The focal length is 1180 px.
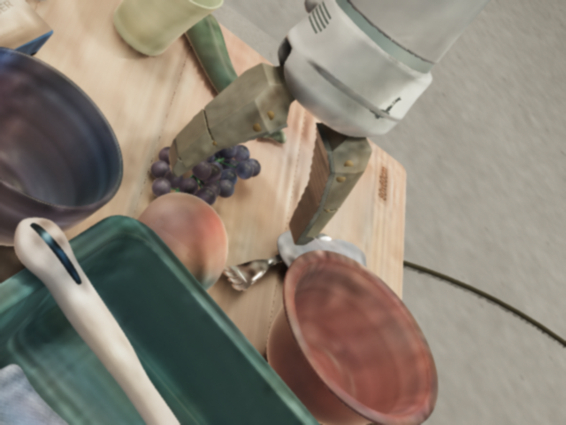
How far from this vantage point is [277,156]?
3.809ft

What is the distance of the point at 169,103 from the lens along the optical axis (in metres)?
1.089

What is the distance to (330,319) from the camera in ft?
3.309

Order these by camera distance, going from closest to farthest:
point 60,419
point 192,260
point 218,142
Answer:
point 60,419 → point 218,142 → point 192,260

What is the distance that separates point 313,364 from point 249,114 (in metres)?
0.207

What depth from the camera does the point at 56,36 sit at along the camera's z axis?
103.2cm

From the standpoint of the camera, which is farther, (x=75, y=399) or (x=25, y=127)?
(x=25, y=127)

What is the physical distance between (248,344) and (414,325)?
0.205 metres

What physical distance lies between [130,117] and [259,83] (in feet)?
0.906

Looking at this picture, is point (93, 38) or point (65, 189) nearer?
point (65, 189)

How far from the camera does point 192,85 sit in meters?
1.134

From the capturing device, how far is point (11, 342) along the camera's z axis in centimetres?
78.4

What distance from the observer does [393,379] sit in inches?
38.86

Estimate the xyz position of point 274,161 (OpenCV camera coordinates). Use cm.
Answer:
(-0.8, -5.0, 115.2)

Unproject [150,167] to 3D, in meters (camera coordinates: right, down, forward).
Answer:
(-0.112, -0.038, 1.002)

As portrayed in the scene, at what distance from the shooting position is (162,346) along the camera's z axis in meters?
0.859

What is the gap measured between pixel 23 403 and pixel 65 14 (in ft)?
1.482
